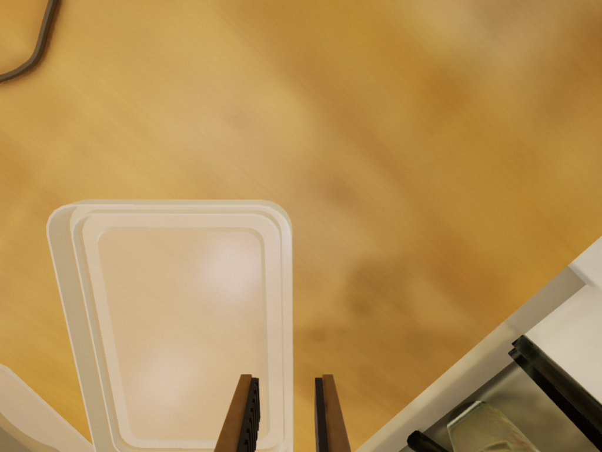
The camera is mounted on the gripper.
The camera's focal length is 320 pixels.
From the lens, the thin black cable at [41, 42] is about 13cm away.
The estimated depth of point [238, 390] from the camera is 12cm.
In camera coordinates, point [340, 416] has a depth of 11cm.
